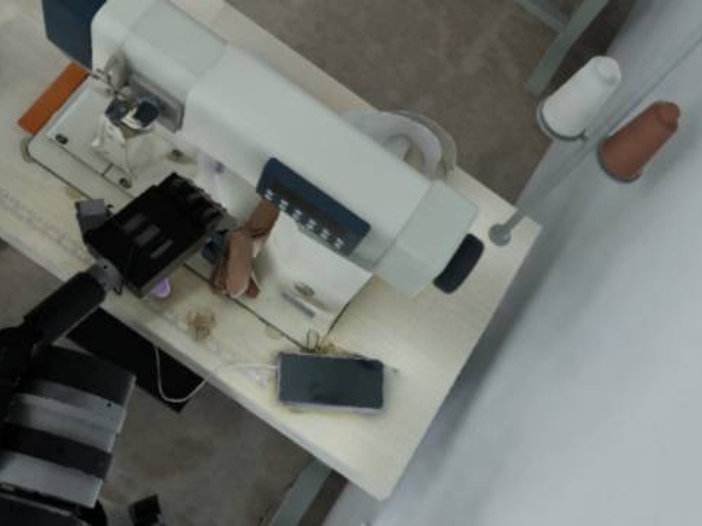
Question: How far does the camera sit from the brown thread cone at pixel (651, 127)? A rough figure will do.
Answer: 1.4m

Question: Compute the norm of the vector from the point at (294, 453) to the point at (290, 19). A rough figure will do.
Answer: 1.2m

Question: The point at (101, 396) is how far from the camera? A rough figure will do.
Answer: 0.9m

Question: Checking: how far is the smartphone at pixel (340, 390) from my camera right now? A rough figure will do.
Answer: 1.6m

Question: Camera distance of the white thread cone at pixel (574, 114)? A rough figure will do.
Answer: 1.4m

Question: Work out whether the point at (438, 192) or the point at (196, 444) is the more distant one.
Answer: the point at (196, 444)

